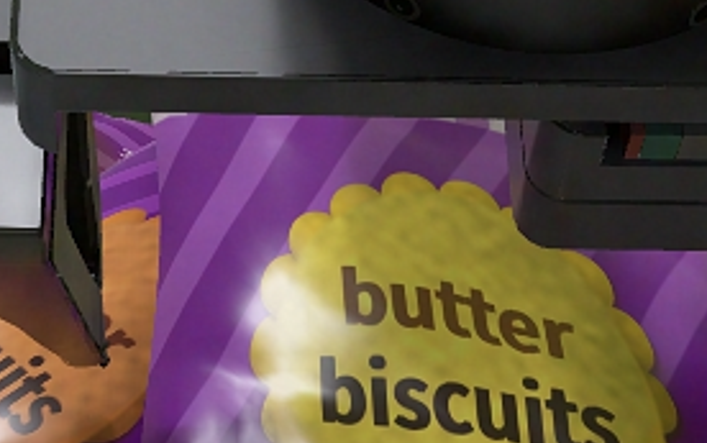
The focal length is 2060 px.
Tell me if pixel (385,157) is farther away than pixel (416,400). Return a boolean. True
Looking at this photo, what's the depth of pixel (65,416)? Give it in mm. 297mm.
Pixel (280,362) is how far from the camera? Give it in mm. 283mm.
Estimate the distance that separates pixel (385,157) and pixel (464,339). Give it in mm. 44mm.
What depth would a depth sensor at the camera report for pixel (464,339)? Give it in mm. 284mm.
